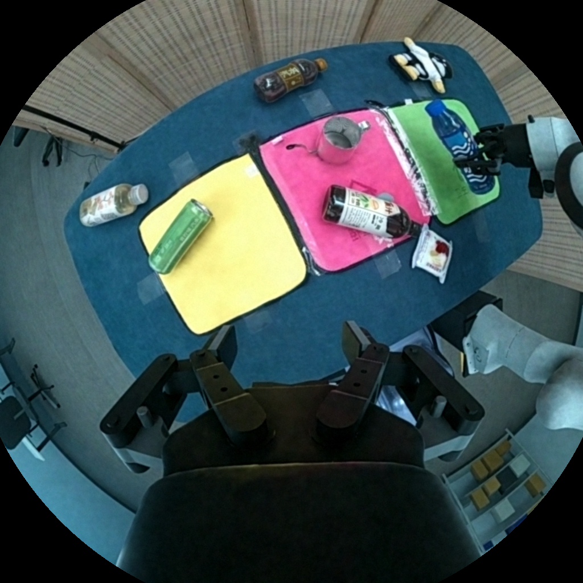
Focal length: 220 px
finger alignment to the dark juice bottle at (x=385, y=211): Right by 16.4 cm and up by 11.3 cm.
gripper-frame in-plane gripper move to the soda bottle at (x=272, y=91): Left by 2.8 cm and up by 34.8 cm.
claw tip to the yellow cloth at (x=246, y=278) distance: 29.6 cm.
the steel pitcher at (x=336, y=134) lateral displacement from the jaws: Right by 9.7 cm.
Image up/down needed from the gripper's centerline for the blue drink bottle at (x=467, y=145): Up.
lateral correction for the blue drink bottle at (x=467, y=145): Right.
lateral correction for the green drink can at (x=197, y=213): Left by 15.3 cm.
